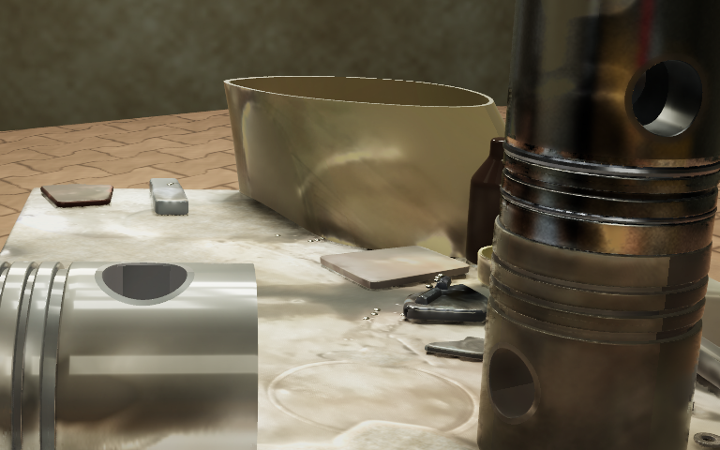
Query: Looking at this photo, is the grey metal block at (174, 204) farther from the camera than the black bracket at (441, 295)?
Result: Yes
Query: Of the two, the flat rectangular plate at (402, 266) and pixel (9, 338), which is closest to the camera?
Result: Pixel (9, 338)
Query: From the camera, how far is pixel (692, 83)?
Result: 503 mm
Query: Can you tell how far pixel (608, 16) is from the camera?
Result: 485 mm
Query: The grey metal block at (174, 204) is how far from the flat rectangular plate at (402, 266)?
Result: 266 mm
Query: is the camera less than 400 mm away from pixel (533, 238)
Result: No
